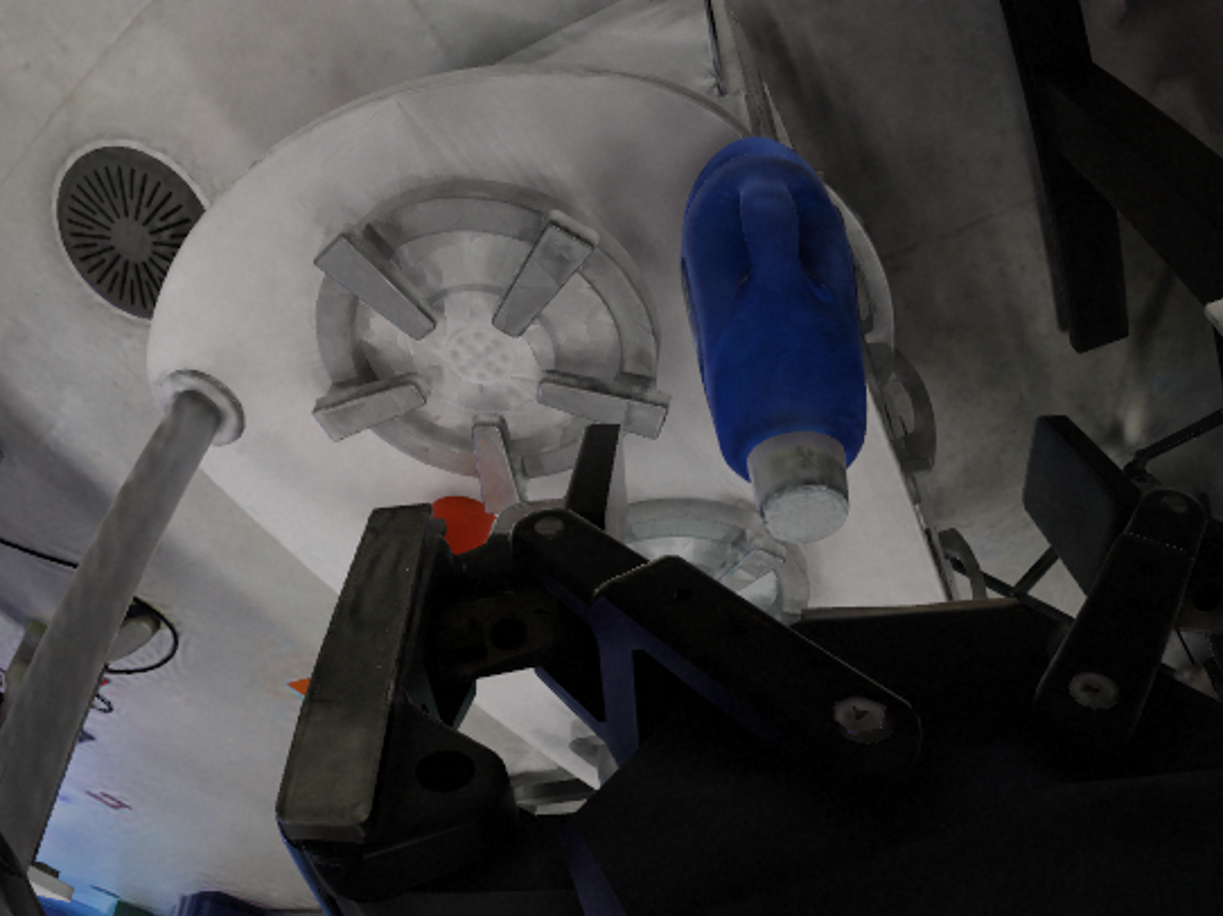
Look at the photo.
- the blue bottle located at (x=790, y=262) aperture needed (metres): 0.04
